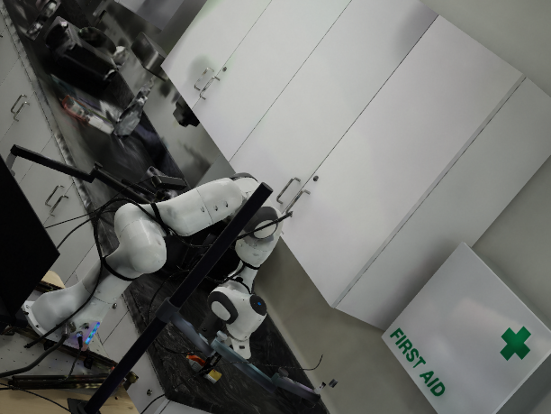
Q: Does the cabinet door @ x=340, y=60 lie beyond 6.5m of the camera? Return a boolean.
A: false
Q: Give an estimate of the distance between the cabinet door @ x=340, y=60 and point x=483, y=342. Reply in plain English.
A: Measured point to point, the cabinet door @ x=340, y=60 and point x=483, y=342 are 1.19m apart.
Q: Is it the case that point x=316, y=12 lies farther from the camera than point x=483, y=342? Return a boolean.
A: true
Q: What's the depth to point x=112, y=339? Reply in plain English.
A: Point x=112, y=339 has a depth from the camera of 3.15m.
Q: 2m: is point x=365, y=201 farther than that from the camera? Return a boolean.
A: true
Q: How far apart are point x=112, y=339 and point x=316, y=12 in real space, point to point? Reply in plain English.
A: The direct distance between point x=112, y=339 and point x=316, y=12 works out to 1.45m.
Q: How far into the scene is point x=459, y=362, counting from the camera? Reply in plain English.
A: The distance from the camera to point x=459, y=362 is 2.65m.
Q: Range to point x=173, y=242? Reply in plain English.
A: Looking through the camera, point x=173, y=242 is about 3.44m away.
